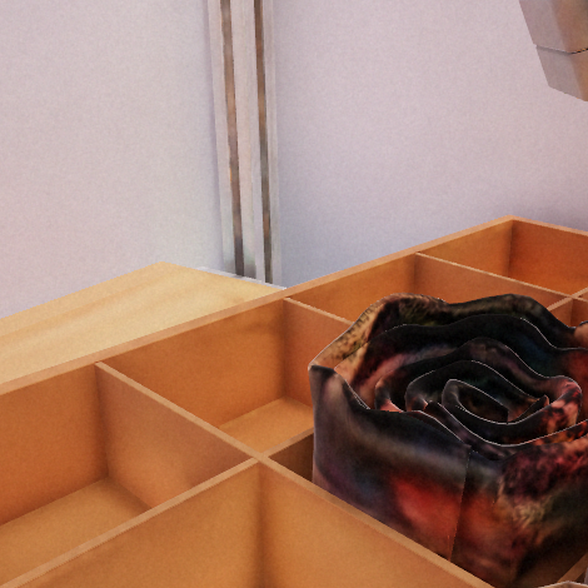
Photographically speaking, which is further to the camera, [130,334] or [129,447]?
[130,334]

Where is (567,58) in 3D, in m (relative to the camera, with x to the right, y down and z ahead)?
(0.060, -0.052, 0.171)

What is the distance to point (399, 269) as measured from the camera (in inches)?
14.32

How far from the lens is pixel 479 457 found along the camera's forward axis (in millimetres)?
161

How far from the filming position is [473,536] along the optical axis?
16.7cm

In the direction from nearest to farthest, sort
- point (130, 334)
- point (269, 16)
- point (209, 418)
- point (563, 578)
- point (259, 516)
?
point (563, 578), point (259, 516), point (209, 418), point (130, 334), point (269, 16)

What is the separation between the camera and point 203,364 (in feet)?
0.973

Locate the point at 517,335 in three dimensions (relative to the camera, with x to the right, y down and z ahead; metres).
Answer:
(0.065, 0.012, 0.222)

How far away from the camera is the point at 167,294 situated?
0.461 meters

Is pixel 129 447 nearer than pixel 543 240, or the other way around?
pixel 129 447

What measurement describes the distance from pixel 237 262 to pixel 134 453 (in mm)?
315

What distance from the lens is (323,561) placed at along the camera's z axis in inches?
7.74

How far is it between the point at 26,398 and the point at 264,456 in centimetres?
8.7

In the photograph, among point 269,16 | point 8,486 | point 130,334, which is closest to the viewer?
point 8,486

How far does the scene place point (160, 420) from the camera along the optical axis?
0.790 ft

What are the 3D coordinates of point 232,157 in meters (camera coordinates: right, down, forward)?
(-0.041, -0.092, 0.540)

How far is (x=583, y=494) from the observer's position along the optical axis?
0.168 m

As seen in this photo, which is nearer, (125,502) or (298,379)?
(125,502)

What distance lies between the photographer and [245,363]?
1.022 ft

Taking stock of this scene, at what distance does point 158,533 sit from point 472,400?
8.7 centimetres

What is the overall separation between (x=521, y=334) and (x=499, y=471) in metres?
0.071

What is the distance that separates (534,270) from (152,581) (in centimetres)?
29.2

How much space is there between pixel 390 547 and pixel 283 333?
0.154 metres
